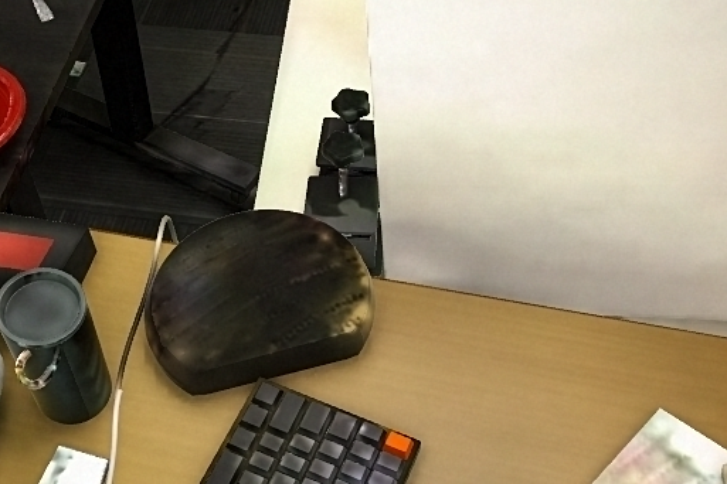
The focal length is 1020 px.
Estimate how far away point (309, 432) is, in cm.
85.7
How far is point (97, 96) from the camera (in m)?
2.30
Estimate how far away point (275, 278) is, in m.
0.93
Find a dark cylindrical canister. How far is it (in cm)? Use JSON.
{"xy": [68, 357], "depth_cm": 83.0}
